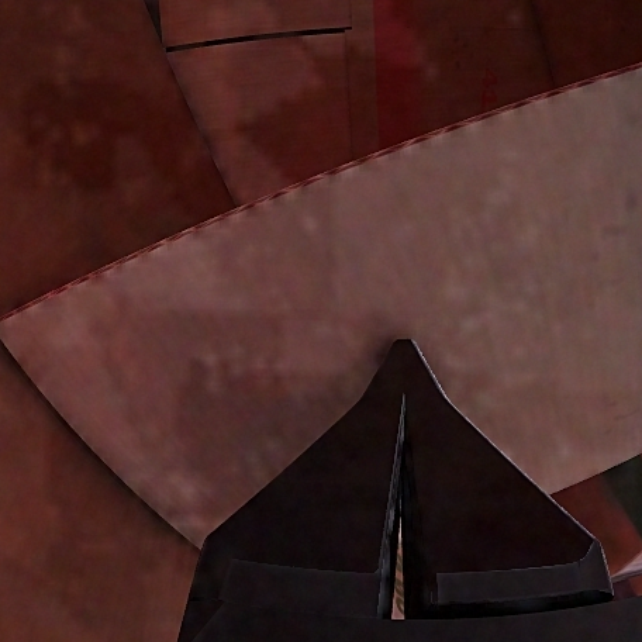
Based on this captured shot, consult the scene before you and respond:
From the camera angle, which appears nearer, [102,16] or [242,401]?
[242,401]

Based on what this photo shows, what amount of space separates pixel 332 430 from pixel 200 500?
0.344 ft

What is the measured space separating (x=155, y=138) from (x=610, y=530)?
0.927m

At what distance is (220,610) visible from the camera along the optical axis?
0.042m

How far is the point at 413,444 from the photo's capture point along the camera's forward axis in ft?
0.222

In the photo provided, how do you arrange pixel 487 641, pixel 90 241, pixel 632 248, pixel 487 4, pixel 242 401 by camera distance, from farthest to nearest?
pixel 487 4 → pixel 90 241 → pixel 242 401 → pixel 632 248 → pixel 487 641

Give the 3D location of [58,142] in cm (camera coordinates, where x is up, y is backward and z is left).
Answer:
(6.7, -17.1, 11.0)

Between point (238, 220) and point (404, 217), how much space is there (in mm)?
35

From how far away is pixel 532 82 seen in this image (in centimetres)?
31.0

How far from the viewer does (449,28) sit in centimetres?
29.1

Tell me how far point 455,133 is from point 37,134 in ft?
0.519

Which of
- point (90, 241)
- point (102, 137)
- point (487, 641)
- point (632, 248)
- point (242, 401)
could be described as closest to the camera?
point (487, 641)

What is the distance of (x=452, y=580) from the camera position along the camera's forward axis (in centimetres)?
4.2

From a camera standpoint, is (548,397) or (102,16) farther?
(102,16)

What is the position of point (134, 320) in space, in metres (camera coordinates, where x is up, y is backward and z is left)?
(-0.001, -0.116, 0.046)

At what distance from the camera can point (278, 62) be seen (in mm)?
309

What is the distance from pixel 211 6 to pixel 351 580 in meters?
0.352

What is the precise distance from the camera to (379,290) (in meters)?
0.110

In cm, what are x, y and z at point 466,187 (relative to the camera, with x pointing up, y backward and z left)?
(2.8, -9.6, -3.0)

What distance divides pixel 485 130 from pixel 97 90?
0.203 m

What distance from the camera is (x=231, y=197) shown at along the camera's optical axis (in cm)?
36.7

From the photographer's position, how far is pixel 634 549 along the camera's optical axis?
66.7 centimetres
